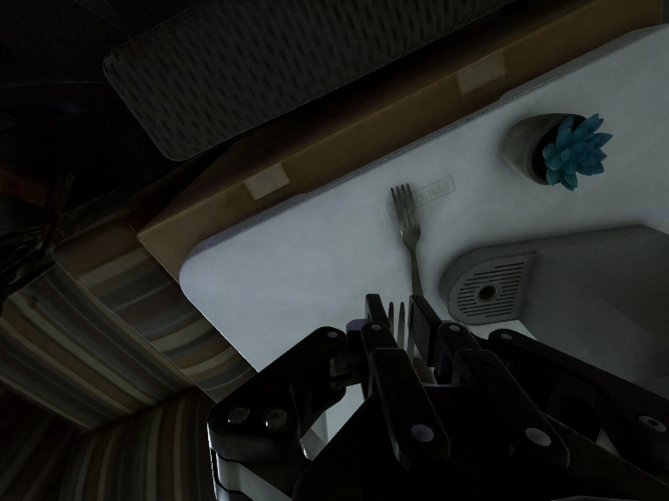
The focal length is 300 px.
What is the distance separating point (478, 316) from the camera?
15.39 inches

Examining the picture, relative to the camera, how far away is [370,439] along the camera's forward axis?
0.07 m

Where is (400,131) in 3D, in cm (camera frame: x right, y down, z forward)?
(7.3, -13.2, 33.5)

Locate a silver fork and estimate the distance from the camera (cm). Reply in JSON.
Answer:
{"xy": [410, 236], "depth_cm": 33.3}

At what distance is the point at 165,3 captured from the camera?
412 millimetres

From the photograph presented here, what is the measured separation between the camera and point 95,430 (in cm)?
82.0

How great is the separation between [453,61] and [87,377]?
0.97m

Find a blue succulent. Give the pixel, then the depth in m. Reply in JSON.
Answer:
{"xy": [564, 151], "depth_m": 0.243}

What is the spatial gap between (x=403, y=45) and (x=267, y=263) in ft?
0.90

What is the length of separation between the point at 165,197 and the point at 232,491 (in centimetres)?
49.3

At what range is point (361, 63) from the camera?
1.019 feet

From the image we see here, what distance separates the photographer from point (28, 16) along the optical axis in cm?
72.9

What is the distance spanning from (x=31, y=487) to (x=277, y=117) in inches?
44.86

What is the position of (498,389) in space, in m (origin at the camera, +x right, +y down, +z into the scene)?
(0.045, 0.038, 0.083)

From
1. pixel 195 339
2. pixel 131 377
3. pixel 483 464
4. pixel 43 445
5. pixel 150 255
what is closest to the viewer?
pixel 483 464

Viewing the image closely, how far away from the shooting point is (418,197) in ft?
1.09

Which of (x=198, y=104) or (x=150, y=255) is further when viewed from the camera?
(x=150, y=255)

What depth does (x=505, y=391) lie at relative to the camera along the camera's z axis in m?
0.08

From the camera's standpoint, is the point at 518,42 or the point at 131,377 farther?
the point at 131,377
